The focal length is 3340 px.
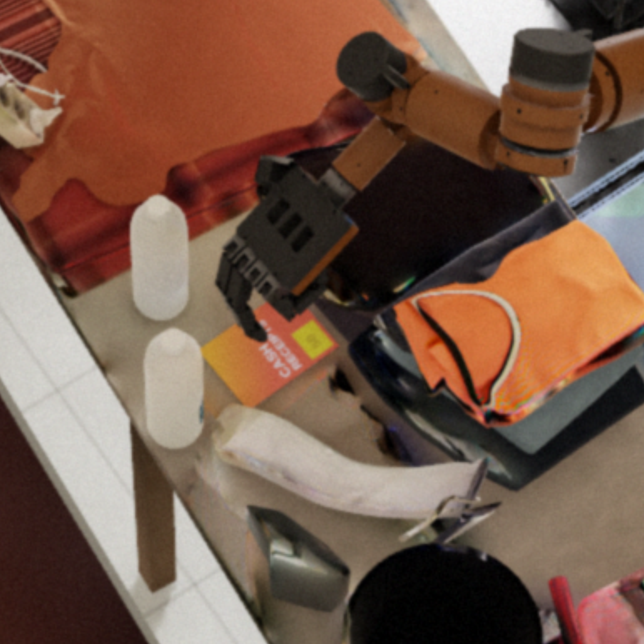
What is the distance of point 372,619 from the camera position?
4.354 meters

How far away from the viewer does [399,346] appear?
4.372 m

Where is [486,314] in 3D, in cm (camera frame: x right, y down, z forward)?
(21.3, -1.0, 431.3)

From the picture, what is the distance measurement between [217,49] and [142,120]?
15.5 cm

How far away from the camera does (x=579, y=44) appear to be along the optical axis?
394.7cm

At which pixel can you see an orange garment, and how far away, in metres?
(526, 306), 4.318 metres

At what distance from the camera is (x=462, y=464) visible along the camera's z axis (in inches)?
171.09

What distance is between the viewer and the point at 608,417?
14.454 feet

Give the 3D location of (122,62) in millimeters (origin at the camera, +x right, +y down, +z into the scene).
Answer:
(-280, -364, 4687)

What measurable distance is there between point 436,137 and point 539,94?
0.648ft

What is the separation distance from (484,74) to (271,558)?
1.216 metres

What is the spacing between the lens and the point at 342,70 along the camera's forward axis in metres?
4.133

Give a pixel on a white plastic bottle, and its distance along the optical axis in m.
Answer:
(176, 389), 4.275 m

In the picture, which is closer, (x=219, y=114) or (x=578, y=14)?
(x=219, y=114)

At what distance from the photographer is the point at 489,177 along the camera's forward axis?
4551 millimetres

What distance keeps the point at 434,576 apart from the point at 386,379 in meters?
0.268

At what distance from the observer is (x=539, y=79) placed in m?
3.919

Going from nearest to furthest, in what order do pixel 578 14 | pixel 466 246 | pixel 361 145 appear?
pixel 361 145
pixel 466 246
pixel 578 14

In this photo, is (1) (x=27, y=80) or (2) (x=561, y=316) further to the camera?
(1) (x=27, y=80)
